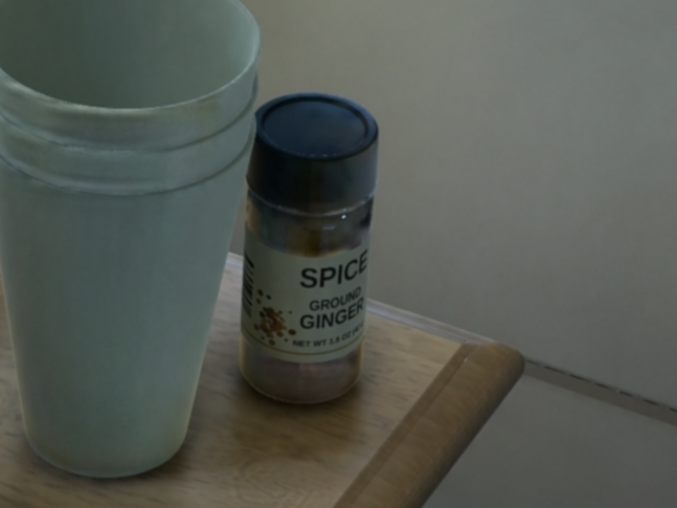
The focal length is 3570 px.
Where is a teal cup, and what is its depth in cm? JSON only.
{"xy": [87, 72], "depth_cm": 119.8}
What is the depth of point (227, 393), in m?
1.26
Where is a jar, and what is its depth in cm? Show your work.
Location: (330, 180)
Edge pixels: (302, 403), (315, 92)
Apparent span = √((315 − 302)² + (403 − 92)²) = 311 px
Real span ≈ 11.0 cm
Depth = focal length × real span / apparent span = 3570 × 11.0 / 311 = 126.3 cm
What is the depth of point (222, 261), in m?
1.18
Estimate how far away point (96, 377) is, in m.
1.18
